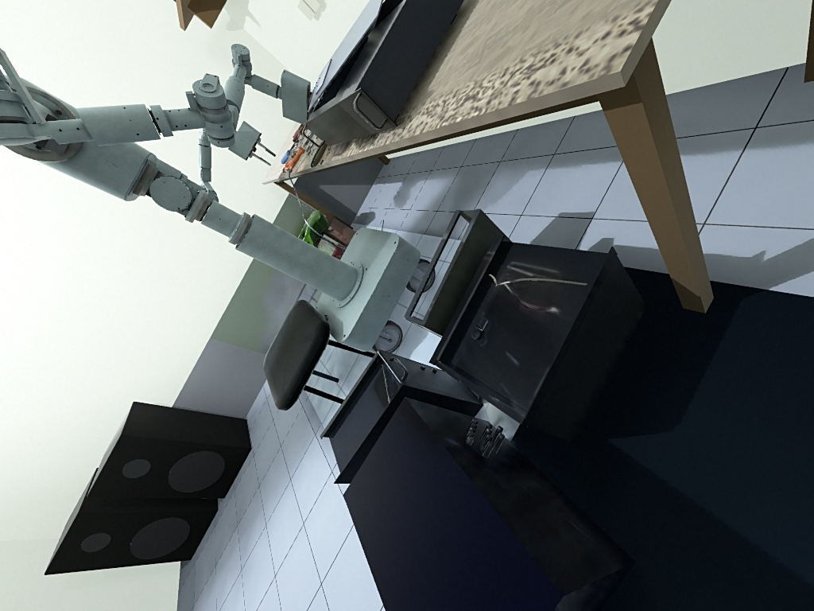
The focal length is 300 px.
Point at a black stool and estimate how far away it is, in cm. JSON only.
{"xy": [293, 336], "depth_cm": 150.0}
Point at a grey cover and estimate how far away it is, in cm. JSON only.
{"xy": [362, 27], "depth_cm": 77.6}
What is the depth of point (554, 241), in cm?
117.0
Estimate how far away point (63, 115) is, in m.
0.762
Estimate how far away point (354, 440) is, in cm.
97.6
